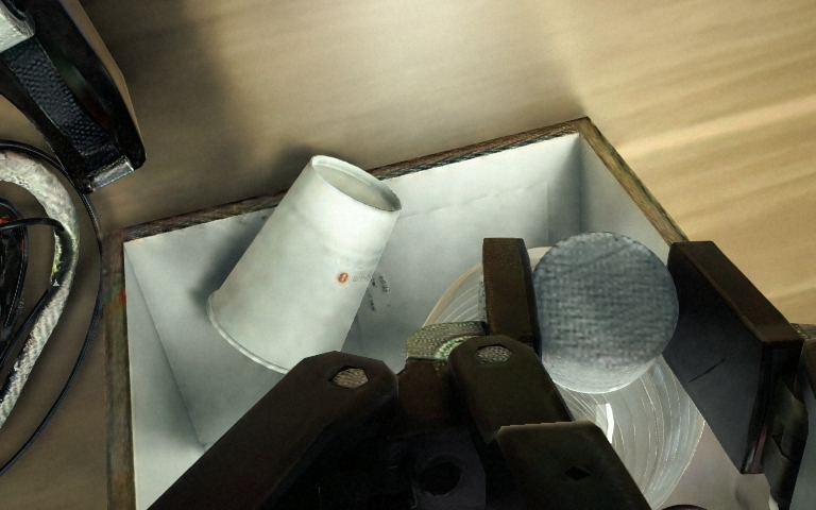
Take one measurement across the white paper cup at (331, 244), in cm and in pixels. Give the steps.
Real size ≈ 13.0 cm
Opposite edges: (249, 357), (380, 180)
Size in the image = √((380 - 249)² + (357 - 180)²) = 220 px
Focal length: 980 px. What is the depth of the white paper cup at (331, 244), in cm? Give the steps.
Depth = focal length × real size / size in the image = 980 × 13.0 / 220 = 57.9 cm
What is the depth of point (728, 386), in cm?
14.3
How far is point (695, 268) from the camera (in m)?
0.154
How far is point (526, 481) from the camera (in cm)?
9.5
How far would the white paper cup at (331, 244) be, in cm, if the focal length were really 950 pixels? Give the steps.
Depth = focal length × real size / size in the image = 950 × 13.0 / 220 = 56.1 cm
